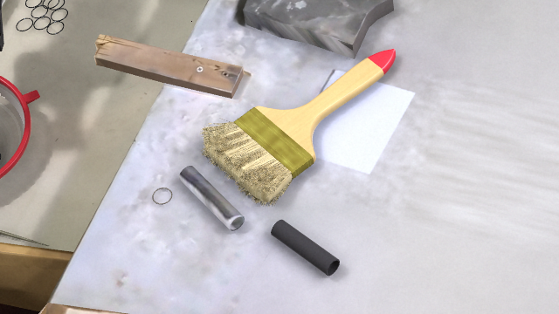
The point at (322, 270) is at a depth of 3.9 ft.
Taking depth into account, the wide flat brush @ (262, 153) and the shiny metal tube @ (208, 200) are 0.2 ft apart.
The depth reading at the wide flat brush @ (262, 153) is 4.1 ft.
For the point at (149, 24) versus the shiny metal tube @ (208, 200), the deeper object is the point at (149, 24).
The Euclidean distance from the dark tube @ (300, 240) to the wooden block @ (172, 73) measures 0.7 ft.
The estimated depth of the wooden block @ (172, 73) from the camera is 4.4 ft.
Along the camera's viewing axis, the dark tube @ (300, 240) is 3.9 ft out.
